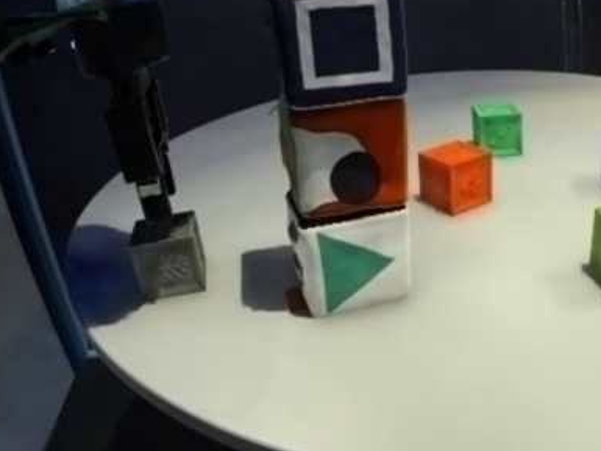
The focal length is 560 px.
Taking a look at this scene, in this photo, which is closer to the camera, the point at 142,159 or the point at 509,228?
the point at 142,159

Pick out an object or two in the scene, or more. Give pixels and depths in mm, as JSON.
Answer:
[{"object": "white picture cube", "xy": [345, 256], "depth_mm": 387}, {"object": "orange cube", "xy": [358, 155], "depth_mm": 361}, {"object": "gray block", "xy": [180, 258], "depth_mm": 452}, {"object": "orange block", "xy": [464, 175], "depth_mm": 518}]

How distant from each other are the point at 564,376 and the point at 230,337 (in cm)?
23.5

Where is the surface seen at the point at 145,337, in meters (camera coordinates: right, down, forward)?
(-0.119, 0.088, 0.414)

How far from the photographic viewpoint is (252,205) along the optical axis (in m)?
0.621

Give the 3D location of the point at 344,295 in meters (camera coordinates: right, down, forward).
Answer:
(0.032, 0.051, 0.402)

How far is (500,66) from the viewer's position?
1.269 meters

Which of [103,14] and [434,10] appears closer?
[103,14]

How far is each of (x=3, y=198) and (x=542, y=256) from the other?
48.66 inches

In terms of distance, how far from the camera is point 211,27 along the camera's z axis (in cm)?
121.1

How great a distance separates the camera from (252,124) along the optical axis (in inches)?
36.99

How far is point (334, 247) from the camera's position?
15.04 inches

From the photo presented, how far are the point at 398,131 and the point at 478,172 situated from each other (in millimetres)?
200

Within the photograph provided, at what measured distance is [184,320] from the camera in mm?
430

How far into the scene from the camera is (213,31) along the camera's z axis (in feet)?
3.991

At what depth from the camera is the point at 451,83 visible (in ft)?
3.343

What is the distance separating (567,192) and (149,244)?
41.6cm
